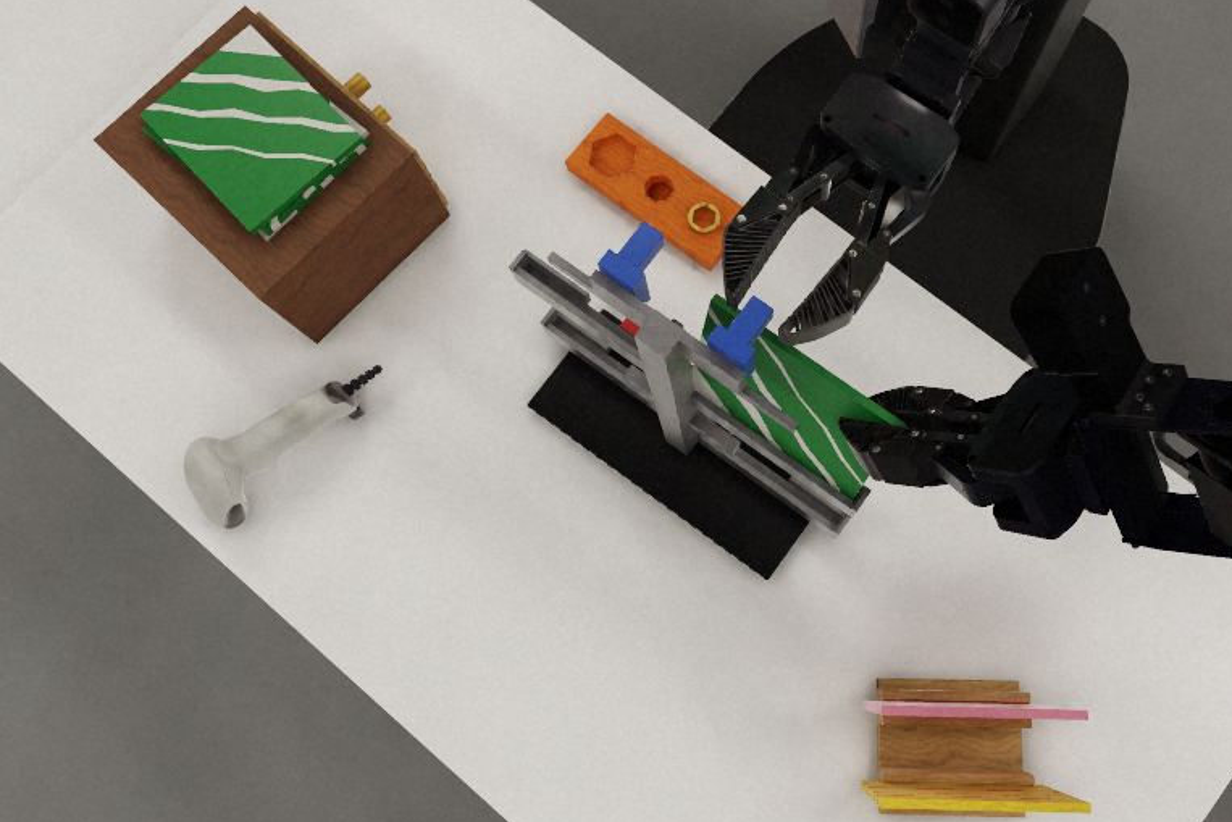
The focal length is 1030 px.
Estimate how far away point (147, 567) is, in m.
1.687
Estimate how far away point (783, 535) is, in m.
0.907
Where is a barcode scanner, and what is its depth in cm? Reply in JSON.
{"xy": [223, 480], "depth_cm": 86.3}
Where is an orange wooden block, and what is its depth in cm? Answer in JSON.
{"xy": [657, 175], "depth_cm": 98.0}
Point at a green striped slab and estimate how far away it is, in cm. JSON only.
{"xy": [209, 118], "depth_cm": 86.5}
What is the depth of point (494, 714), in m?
0.890
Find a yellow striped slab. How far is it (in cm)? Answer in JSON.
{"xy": [972, 798], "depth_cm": 75.2}
